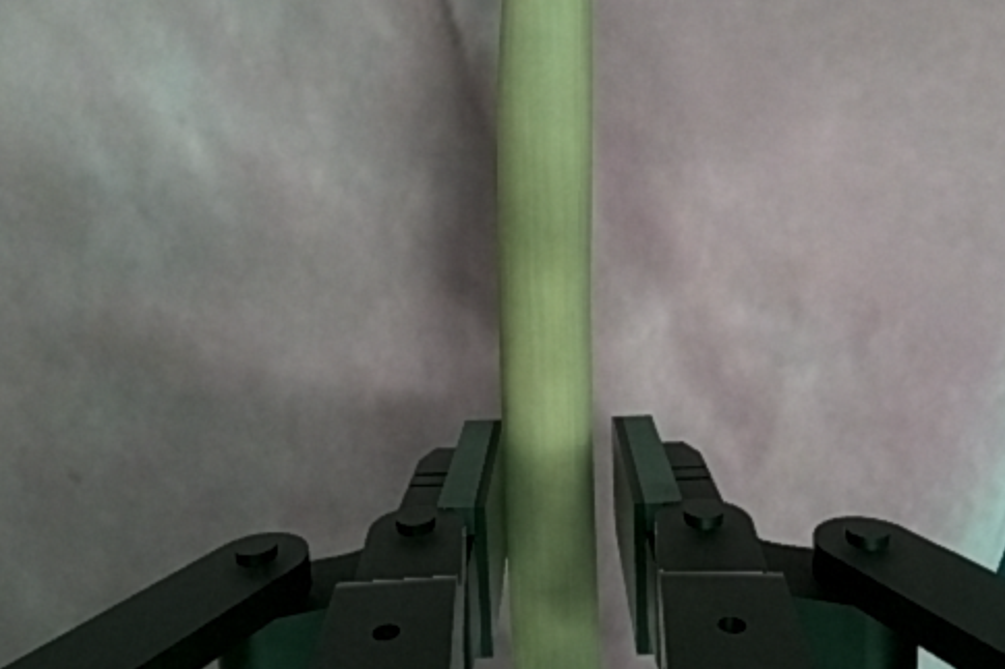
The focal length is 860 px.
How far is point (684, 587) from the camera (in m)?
0.08
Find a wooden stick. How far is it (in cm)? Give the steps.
Position in the image: (527, 170)
Endpoints: (497, 221), (592, 221)
Size in the image = 592 − 497 = 95 px
Actual size ≈ 1.5 cm
Depth = focal length × actual size / size in the image = 860 × 1.5 / 95 = 13.6 cm
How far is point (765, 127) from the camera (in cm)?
17.7
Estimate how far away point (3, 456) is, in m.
0.19
